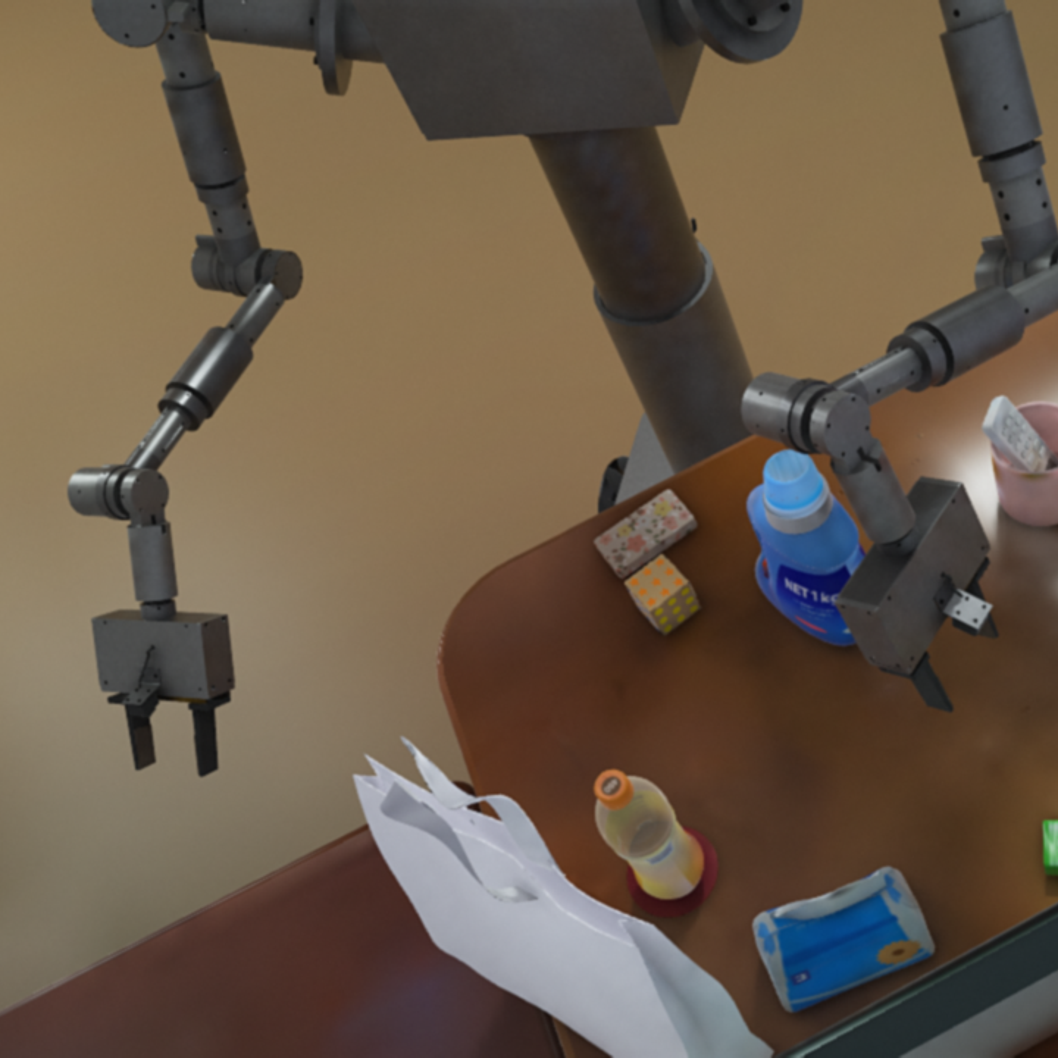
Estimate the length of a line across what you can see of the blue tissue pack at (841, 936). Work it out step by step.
True size ≈ 14.5 cm
Edge pixels: (767, 967), (918, 905)
Size in the image = √((918 - 767)² + (967 - 905)²) = 163 px
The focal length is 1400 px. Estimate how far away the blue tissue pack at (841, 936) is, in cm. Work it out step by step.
Distance from the camera = focal length · true size / size in the image = 1400 · 14.5 / 163 = 124.5 cm
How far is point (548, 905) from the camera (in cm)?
102.9
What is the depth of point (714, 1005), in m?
1.12
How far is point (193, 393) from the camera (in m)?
1.57
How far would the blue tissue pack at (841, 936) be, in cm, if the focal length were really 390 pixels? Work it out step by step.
Distance from the camera = focal length · true size / size in the image = 390 · 14.5 / 163 = 34.7 cm
